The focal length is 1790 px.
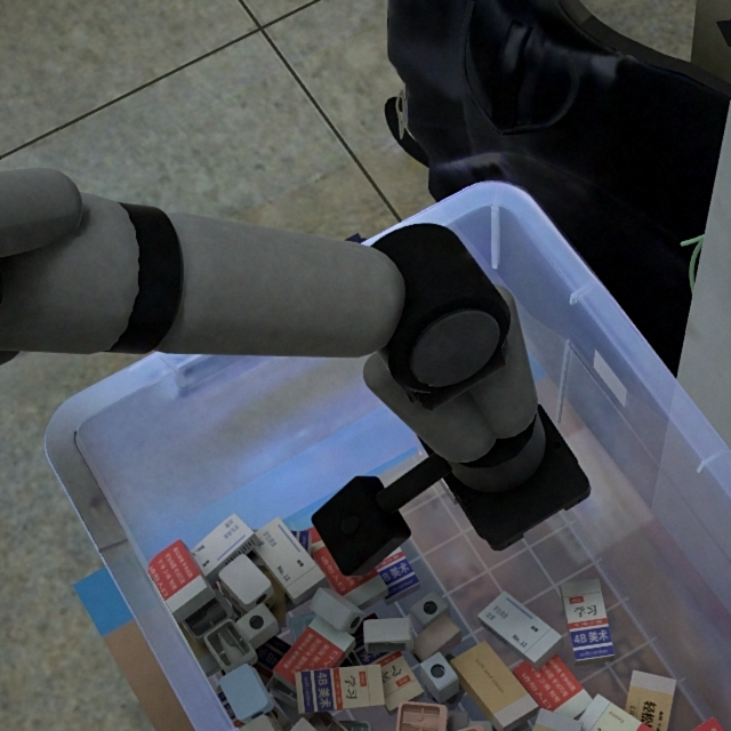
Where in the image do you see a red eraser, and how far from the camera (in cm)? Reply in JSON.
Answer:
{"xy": [318, 637], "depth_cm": 104.1}

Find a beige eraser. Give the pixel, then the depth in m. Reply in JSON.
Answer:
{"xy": [482, 664], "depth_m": 1.037}

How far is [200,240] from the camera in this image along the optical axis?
758 mm

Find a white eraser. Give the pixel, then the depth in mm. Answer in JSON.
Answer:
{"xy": [275, 538], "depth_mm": 1062}

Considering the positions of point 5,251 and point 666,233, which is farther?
point 666,233

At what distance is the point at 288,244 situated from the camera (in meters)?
0.79

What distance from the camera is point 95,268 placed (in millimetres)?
721

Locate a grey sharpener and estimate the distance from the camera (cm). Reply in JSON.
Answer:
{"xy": [427, 616], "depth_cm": 104.9}

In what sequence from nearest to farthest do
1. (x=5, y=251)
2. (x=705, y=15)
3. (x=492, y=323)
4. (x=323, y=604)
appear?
(x=5, y=251) → (x=492, y=323) → (x=323, y=604) → (x=705, y=15)

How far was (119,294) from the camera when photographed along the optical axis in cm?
72.9

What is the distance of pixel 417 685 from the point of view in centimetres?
103.6

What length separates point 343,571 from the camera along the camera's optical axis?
0.98m

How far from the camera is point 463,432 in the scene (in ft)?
3.03

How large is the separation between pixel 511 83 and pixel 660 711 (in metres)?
0.37

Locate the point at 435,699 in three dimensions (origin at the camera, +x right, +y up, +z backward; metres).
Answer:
(0.041, -0.196, -1.051)

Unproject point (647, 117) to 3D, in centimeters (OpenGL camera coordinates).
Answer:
(15.5, 13.7, -98.8)

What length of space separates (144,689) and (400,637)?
6.37 inches

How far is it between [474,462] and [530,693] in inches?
6.84

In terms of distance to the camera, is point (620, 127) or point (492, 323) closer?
point (492, 323)

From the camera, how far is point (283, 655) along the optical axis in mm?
1050

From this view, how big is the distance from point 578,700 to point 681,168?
31.2 cm
